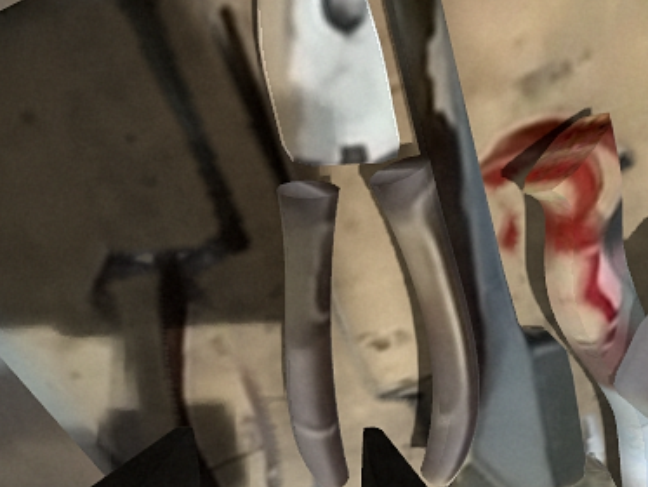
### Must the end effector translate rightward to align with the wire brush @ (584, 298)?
Yes

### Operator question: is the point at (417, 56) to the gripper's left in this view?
No

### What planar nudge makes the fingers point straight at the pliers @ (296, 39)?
0.1 centimetres to the right, then 6.9 centimetres up

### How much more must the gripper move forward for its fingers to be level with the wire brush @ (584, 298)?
Around 7.4 centimetres

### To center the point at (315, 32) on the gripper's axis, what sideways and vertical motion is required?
0.5 centimetres to the right, then 7.0 centimetres up

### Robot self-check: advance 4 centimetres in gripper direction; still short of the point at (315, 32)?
Yes

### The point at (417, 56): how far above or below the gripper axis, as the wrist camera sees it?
6.5 centimetres up

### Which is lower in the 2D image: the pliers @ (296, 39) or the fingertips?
The fingertips

